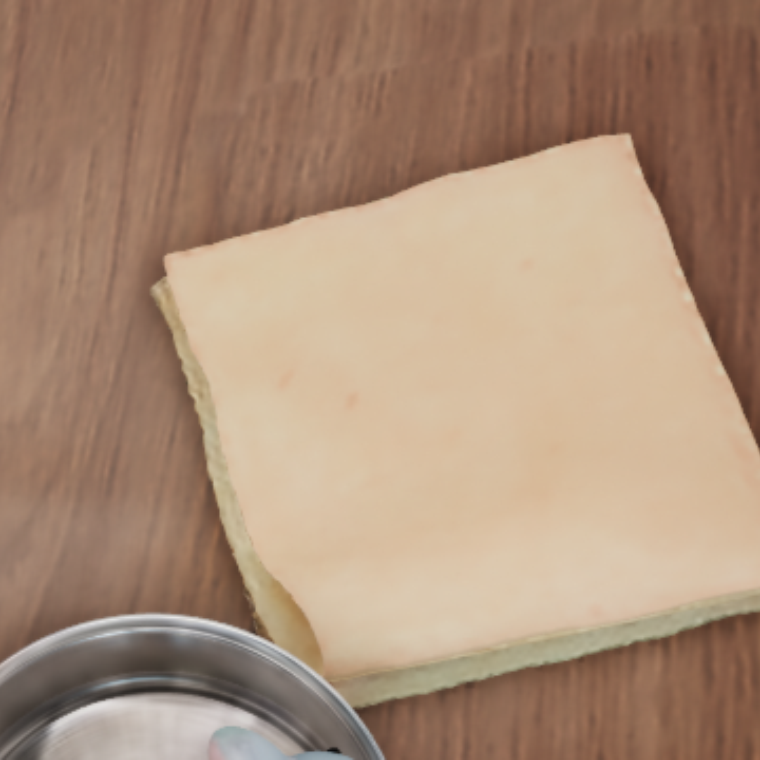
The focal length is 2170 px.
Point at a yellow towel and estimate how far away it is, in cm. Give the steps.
Position in the image: (385, 539)
Edge pixels: (217, 502), (719, 360)
Span in pixels = √((719 - 217)² + (502 - 360)²) = 522 px
Real span ≈ 10.6 cm
Distance = focal length × real span / span in pixels = 2170 × 10.6 / 522 = 44.1 cm
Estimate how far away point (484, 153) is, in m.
0.47
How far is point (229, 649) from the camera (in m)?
0.41
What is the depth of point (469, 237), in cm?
45.9
